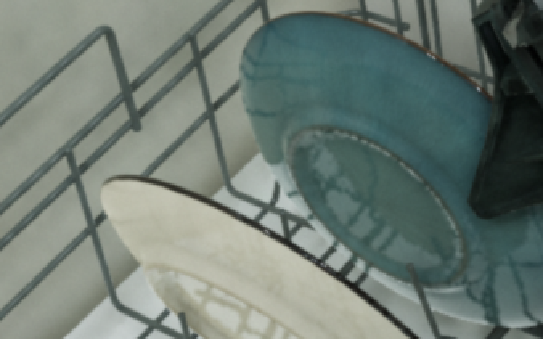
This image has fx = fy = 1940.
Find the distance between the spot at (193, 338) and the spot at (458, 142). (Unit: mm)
approx. 244mm

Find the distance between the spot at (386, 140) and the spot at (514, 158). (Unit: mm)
approx. 69mm

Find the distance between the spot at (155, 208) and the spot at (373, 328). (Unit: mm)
approx. 119mm

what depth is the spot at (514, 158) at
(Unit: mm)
approx. 907mm

